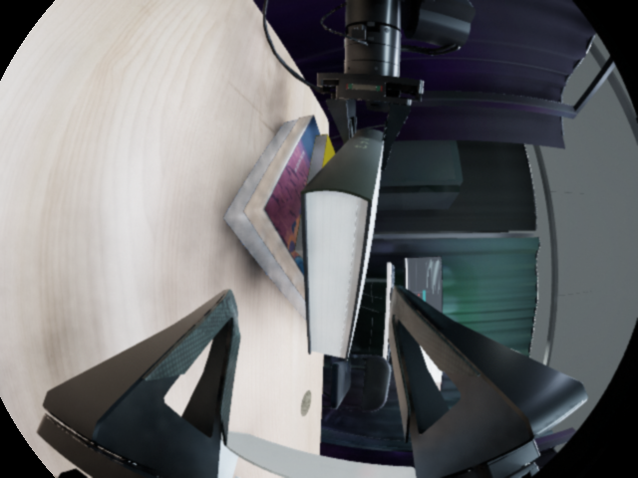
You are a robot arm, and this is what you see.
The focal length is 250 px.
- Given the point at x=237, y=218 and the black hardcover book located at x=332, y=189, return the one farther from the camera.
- The point at x=237, y=218
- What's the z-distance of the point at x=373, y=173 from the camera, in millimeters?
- ~135 millimeters
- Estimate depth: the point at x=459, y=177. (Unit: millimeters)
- ~1405 millimeters
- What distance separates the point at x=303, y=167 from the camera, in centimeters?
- ~23.2 centimeters
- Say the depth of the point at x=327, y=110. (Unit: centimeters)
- ~141.9 centimeters
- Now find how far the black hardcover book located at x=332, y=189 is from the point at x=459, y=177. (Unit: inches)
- ~64.4 inches
